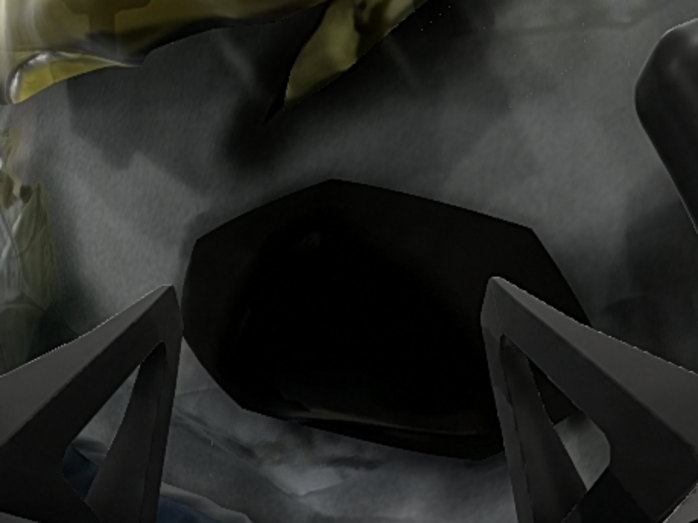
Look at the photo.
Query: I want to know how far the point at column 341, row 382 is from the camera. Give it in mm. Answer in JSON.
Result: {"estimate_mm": 234}
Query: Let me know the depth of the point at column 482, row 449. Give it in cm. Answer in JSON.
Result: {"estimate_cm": 22.4}
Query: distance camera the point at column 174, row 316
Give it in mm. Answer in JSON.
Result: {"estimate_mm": 113}
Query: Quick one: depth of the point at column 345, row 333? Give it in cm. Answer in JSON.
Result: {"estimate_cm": 23.2}
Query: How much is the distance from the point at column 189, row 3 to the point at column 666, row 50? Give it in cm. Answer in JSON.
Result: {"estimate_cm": 20.8}
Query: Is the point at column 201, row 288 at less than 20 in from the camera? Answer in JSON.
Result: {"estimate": true}
